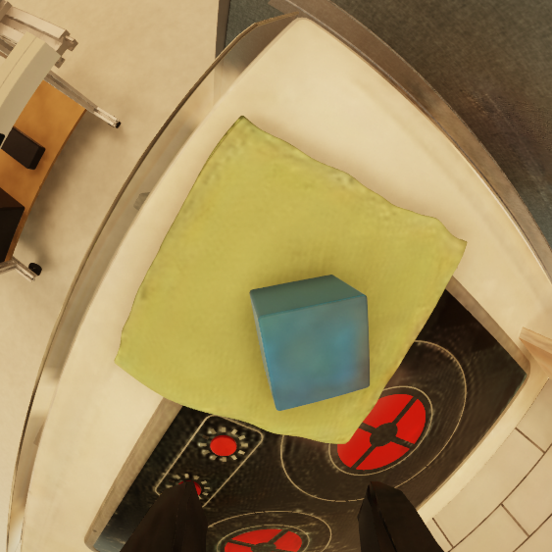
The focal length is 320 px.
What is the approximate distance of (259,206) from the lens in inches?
4.05

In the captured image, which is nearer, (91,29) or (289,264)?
(289,264)

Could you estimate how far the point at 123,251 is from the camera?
110 mm

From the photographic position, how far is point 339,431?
0.415 ft

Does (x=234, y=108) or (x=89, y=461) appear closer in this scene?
(x=234, y=108)

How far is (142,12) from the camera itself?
0.611m

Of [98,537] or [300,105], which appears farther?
[98,537]

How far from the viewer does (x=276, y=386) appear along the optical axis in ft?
0.277

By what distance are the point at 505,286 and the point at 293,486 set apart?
6.20 inches

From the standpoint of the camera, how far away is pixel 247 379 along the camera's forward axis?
11.2 cm

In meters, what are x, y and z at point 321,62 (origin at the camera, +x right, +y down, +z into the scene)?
(0.017, -0.085, 0.106)

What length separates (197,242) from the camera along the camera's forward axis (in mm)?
104

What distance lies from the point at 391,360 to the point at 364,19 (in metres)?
0.286

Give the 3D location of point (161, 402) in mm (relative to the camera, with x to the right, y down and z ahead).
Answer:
(-50, 54, 123)

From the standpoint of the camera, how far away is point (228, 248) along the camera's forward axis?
104 mm

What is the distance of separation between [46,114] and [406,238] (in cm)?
84.3

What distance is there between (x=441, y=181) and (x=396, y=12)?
0.625 feet
